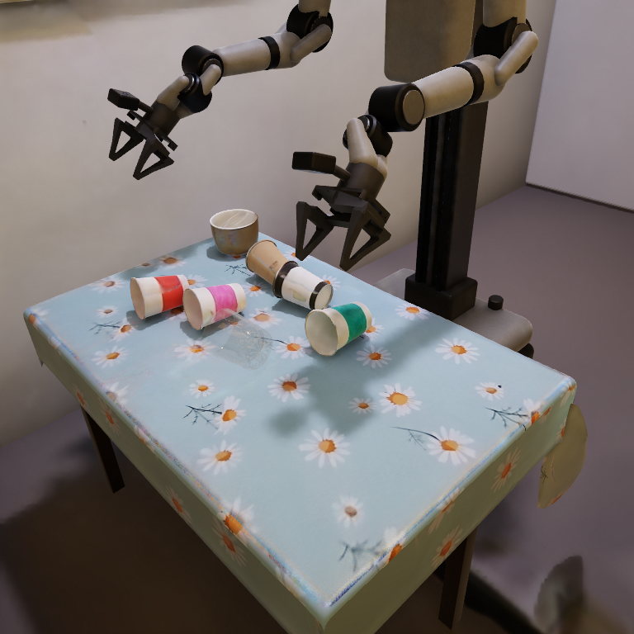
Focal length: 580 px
Which is at a greater distance from the camera, the white paper cup at (295, 277) or the ceramic mug at (242, 231)? -> the ceramic mug
Is the surface at (93, 220) more distant from the camera than 30 inches? Yes or no? -> yes
From this vantage point, how far off is the clear tumbler at (232, 338)? -> 34.9 inches
Who is nearer to the camera, the surface at (593, 574) or the surface at (566, 423)? -> the surface at (566, 423)
